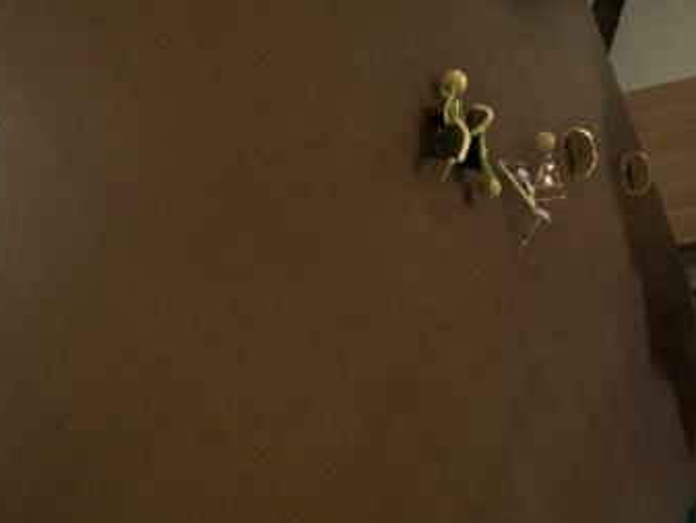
The depth of the gold ring seen at 583,139 minus the depth of the spot at 403,366 comes out to 0.137 metres.
The z-distance from the camera to the spot at 40,443 is 0.171 metres.
From the viewpoint of this photo, the spot at 172,505 is 0.195 metres away.
The spot at 440,40 has a depth from the camera of 0.326 metres.
In this image, the depth of the spot at 46,216 is roughly 0.179 metres.
The segment joining the spot at 46,216 and the gold ring seen at 583,139 has a length of 0.275 metres.
In camera coordinates, the spot at 378,329 has a depth of 0.268 metres.
